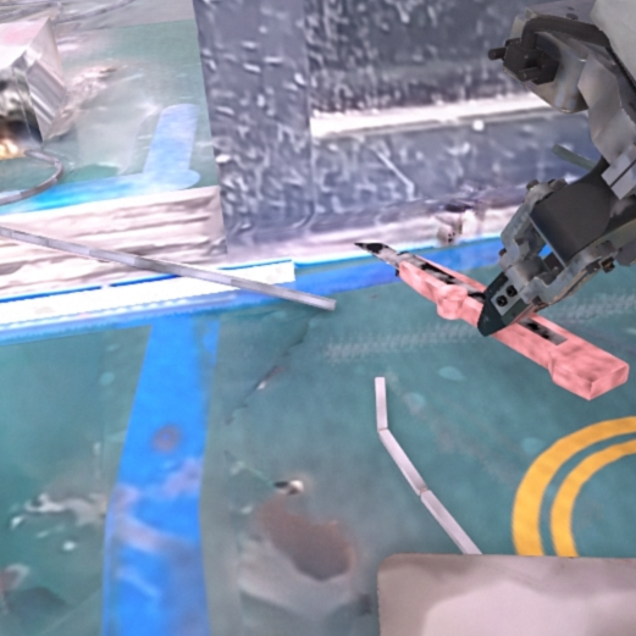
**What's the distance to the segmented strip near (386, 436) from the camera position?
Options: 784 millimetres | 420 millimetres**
420 millimetres

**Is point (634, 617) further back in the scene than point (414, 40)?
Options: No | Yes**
No

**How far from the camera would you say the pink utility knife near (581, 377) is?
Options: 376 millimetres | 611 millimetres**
376 millimetres

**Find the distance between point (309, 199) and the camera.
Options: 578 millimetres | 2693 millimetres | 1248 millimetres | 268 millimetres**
578 millimetres

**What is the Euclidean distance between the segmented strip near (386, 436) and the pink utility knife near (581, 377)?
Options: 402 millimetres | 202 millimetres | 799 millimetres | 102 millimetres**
102 millimetres

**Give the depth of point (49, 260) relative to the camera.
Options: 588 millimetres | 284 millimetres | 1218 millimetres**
588 millimetres

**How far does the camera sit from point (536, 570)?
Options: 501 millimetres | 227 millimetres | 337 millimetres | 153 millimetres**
337 millimetres

